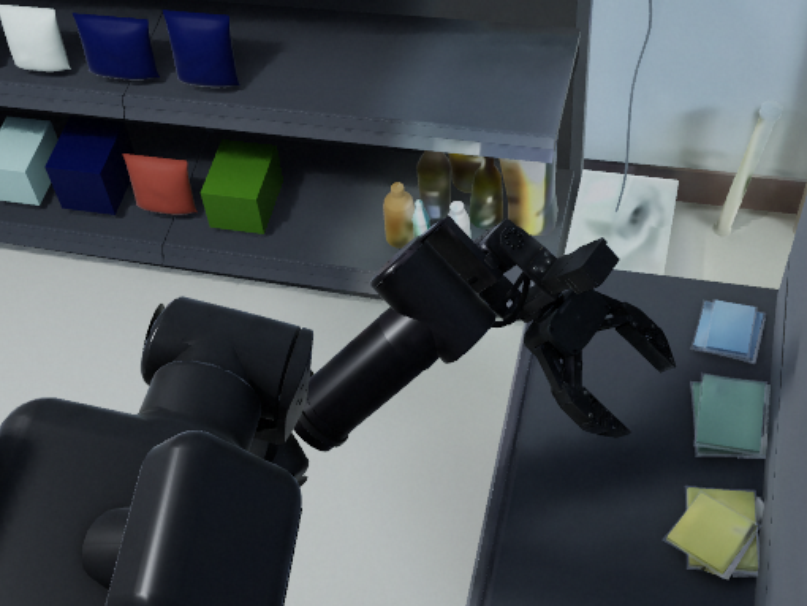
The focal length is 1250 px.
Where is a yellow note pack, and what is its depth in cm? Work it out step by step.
Pixel: (706, 535)
Opposite edges: (681, 515), (743, 554)
Size in the image = sqrt((743 - 681)^2 + (554 - 515)^2) = 73 px
Physical size: about 8.1 cm
Distance = focal length * physical size / size in the image = 1250 * 8.1 / 73 = 138.7 cm
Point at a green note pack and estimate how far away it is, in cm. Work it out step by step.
Pixel: (727, 429)
Opposite edges: (697, 409), (768, 420)
Size in the image = sqrt((768 - 697)^2 + (420 - 409)^2) = 72 px
Physical size: about 8.6 cm
Distance = focal length * physical size / size in the image = 1250 * 8.6 / 72 = 149.3 cm
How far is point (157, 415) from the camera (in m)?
1.027
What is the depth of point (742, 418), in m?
1.550
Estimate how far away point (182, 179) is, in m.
2.887
